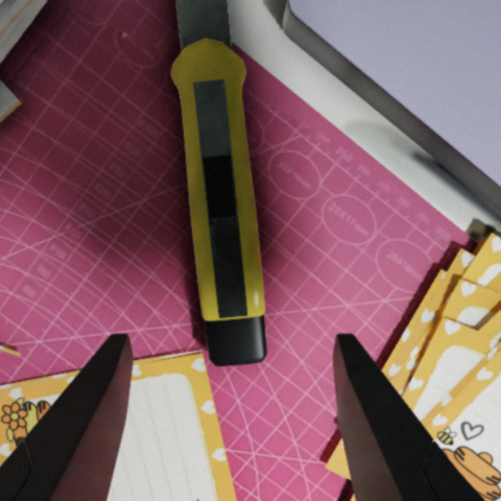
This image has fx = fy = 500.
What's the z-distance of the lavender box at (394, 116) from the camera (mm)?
About 182 mm.
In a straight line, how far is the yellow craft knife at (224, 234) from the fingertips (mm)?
About 64 mm.
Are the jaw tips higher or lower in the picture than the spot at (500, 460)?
Higher.
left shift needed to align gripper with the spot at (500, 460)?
No.
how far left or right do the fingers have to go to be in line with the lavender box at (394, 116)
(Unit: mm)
57 mm to the right.
